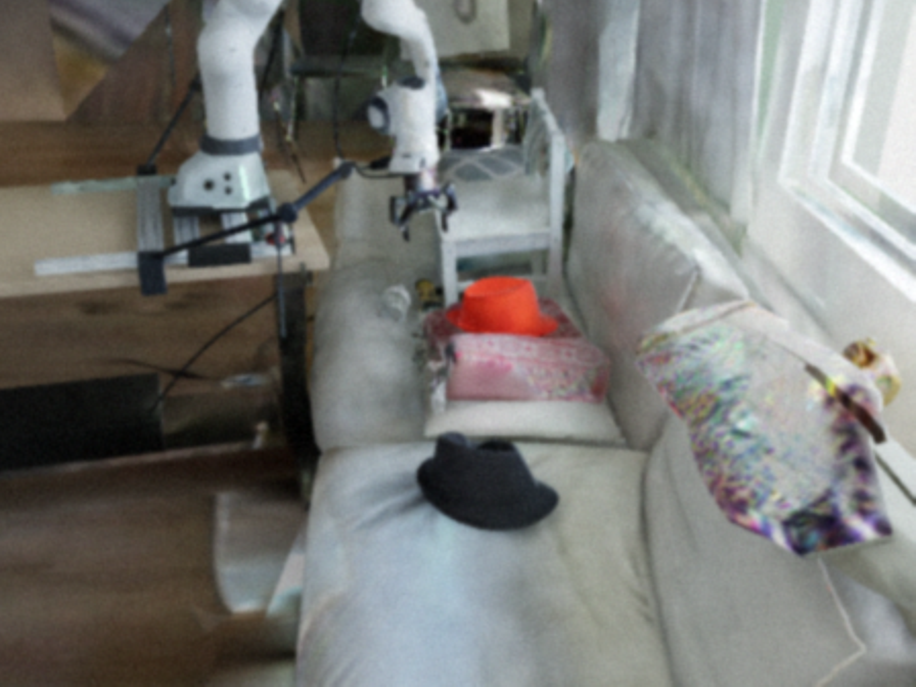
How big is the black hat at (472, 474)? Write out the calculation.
True span ~ 22.7 cm
Edge pixels: (437, 439), (525, 527)
Apparent span = sqrt((525 - 437)**2 + (527 - 439)**2) = 124 px
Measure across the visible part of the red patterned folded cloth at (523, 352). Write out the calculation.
True span ~ 41.4 cm
Edge pixels: (413, 360), (596, 348)
Apparent span = sqrt((596 - 413)**2 + (360 - 348)**2) = 183 px
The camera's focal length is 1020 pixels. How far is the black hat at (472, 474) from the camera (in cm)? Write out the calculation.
Depth = focal length * true span / apparent span = 1020 * 22.7 / 124 = 186.7 cm
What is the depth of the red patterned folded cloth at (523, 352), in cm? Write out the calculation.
Depth = focal length * true span / apparent span = 1020 * 41.4 / 183 = 230.8 cm
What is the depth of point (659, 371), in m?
1.629
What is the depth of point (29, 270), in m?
2.004
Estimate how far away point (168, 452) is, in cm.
246.4
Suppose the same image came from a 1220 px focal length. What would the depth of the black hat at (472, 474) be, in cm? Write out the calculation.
Depth = focal length * true span / apparent span = 1220 * 22.7 / 124 = 223.3 cm
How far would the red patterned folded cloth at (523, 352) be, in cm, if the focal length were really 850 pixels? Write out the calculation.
Depth = focal length * true span / apparent span = 850 * 41.4 / 183 = 192.3 cm
